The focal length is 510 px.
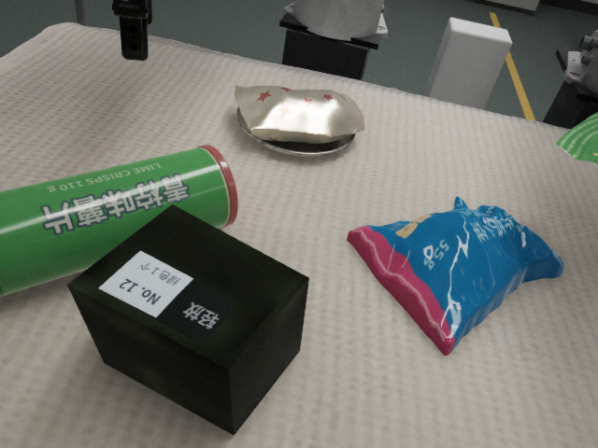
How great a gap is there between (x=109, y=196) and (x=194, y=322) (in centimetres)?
14.5

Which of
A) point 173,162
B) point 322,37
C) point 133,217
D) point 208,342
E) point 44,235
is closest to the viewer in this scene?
point 208,342

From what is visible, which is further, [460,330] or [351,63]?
[351,63]

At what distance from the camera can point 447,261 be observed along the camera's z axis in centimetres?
41.9

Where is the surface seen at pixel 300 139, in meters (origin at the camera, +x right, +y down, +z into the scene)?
(0.002, -0.094, 0.567)

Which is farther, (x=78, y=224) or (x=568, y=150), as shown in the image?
(x=568, y=150)

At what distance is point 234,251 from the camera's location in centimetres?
31.2

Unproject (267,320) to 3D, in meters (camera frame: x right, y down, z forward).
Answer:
(-0.017, 0.053, 0.276)

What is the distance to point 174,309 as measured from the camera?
0.272 meters

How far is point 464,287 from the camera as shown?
40.8 cm

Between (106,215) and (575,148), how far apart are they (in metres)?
0.367

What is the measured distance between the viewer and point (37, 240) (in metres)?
0.337

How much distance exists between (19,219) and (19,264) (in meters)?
0.029

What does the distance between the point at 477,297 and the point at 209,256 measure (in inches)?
8.87

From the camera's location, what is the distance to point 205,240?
315mm

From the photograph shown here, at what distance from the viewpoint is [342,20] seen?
0.829 meters

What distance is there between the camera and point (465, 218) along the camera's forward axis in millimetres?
441

